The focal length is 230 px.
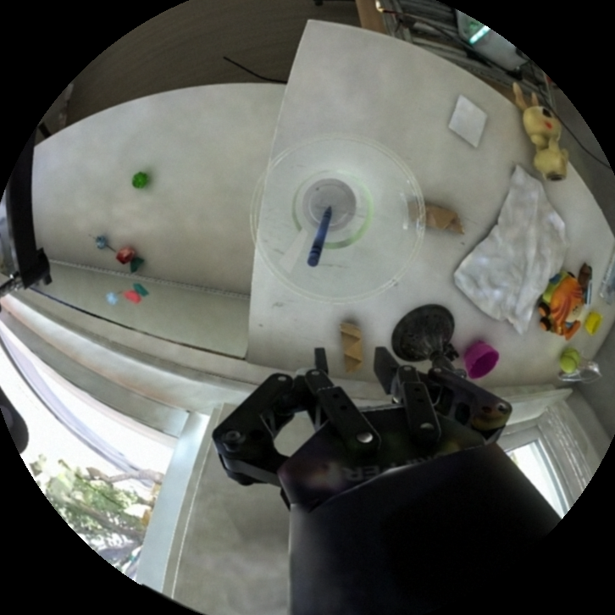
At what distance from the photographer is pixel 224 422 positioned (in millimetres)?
79

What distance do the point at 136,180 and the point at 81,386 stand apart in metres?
0.415

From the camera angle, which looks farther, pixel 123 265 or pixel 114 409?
pixel 123 265

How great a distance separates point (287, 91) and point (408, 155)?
133 millimetres

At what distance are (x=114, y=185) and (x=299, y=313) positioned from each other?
56.5 centimetres

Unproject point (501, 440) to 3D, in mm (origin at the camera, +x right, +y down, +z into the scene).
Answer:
(392, 272, 281)

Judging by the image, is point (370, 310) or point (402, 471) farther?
point (370, 310)

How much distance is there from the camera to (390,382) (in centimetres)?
13.2

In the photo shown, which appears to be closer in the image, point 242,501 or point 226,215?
point 242,501

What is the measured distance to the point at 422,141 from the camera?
16.1 centimetres

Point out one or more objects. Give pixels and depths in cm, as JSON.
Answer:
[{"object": "orange toy car", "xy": [563, 295], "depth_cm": 18.3}, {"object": "blue drawing utensil", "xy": [323, 228], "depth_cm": 16.7}, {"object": "white crumpled cloth", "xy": [518, 236], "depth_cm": 19.0}, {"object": "magenta cup", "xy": [481, 358], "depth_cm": 28.8}, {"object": "dark metal candle holder", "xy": [429, 340], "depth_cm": 24.5}, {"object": "clear container", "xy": [373, 255], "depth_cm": 14.7}]

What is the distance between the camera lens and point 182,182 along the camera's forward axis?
1.213 feet

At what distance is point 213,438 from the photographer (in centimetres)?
7.0

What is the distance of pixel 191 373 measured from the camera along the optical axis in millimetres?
237

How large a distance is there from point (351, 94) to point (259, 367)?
348 mm

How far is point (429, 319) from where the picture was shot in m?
0.253

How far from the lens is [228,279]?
1.588 feet

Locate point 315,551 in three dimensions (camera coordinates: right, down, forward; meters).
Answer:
(0.001, 0.051, 0.027)
